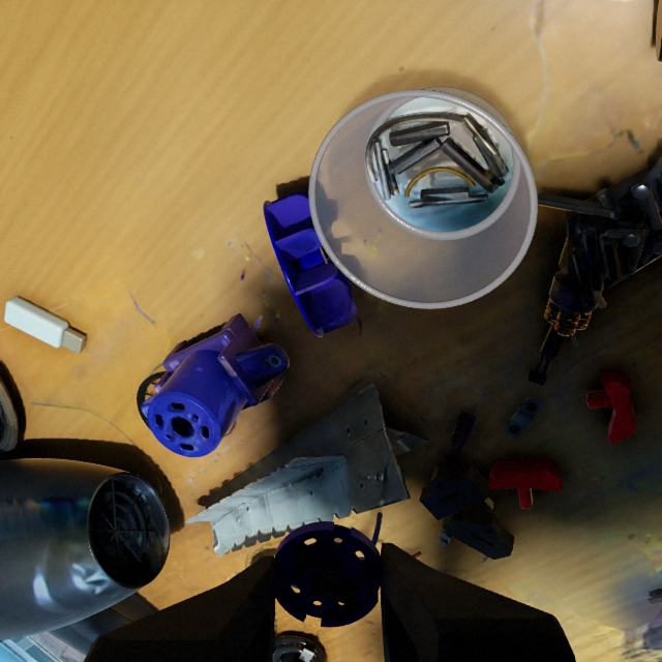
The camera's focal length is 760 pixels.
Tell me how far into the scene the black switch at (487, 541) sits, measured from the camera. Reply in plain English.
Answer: Its depth is about 308 mm.
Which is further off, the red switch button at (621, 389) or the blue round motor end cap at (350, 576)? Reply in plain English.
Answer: Farther: the red switch button
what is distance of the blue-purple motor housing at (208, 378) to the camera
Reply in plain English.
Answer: Approximately 276 mm.
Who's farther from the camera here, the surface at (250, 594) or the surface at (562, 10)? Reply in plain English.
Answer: The farther one is the surface at (562, 10).
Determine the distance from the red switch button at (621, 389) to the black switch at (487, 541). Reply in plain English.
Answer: About 91 mm.
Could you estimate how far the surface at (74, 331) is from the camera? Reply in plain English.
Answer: The depth is 324 mm.
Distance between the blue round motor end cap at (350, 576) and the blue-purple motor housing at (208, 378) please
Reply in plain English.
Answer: Straight line: 112 mm.
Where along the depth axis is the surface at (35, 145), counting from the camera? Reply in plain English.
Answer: Its depth is about 286 mm.
